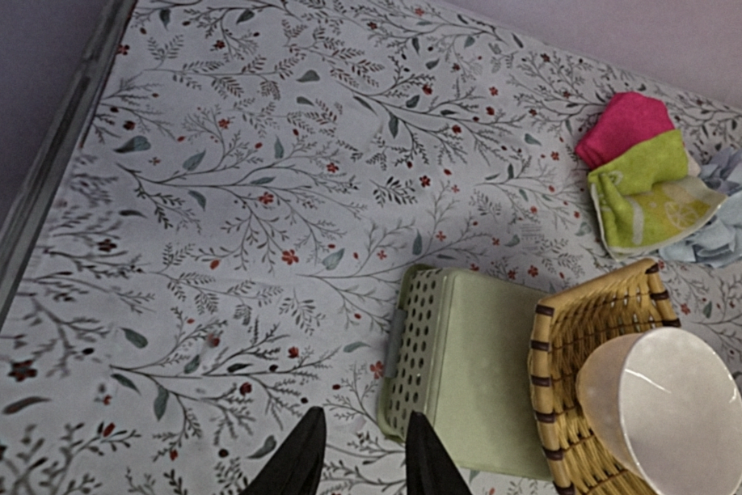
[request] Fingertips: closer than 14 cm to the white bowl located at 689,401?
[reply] No.
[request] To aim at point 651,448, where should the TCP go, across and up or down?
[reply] 22.9 cm to the right / 13.3 cm down.
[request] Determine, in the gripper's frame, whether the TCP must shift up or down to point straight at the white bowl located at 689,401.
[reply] Down.
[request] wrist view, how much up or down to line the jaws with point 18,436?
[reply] 13.8 cm down.
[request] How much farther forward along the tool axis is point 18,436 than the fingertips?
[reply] 7.5 cm.
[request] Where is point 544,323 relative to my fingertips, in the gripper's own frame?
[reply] 13.3 cm to the right / 3.2 cm down / 11.8 cm forward.
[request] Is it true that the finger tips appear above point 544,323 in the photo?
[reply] No.
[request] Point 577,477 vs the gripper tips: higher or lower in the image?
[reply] Lower.
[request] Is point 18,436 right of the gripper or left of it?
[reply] Left.
